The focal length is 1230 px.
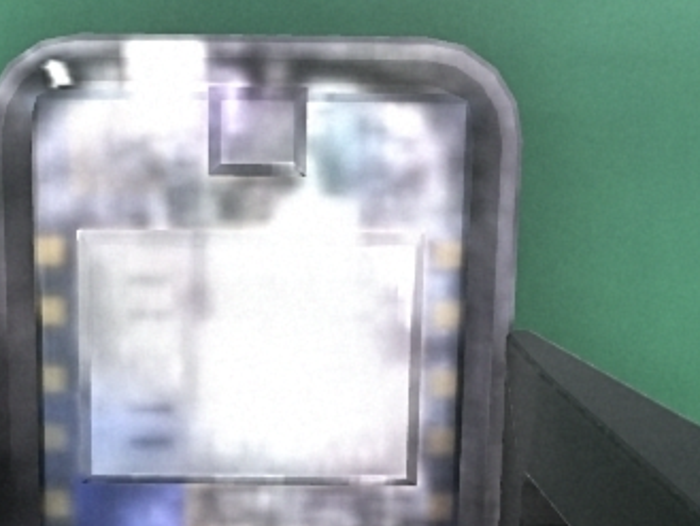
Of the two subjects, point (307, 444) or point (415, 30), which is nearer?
point (307, 444)

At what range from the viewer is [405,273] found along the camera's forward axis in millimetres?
110

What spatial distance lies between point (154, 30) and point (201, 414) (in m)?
0.050

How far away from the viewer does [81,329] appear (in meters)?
0.110

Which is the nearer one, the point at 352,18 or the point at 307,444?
the point at 307,444

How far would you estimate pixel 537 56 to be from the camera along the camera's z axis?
0.471ft

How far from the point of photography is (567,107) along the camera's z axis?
145 mm

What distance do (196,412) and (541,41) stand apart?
6.2 cm

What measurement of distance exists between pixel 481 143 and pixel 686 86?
4.6 cm

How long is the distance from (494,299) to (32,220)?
42mm

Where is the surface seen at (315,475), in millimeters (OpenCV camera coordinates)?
(-3, 19, 113)

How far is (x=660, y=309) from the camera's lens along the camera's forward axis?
0.490 feet

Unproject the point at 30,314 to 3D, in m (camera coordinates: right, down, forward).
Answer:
(-0.029, 0.005, 0.110)

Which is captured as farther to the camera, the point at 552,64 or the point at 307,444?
the point at 552,64

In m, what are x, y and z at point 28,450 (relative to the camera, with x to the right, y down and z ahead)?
(-0.030, 0.017, 0.112)

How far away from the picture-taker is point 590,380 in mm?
95

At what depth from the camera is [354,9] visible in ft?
0.464

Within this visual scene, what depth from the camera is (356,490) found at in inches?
4.53

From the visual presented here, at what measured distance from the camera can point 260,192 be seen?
0.109 metres

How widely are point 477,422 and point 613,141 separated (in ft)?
0.153
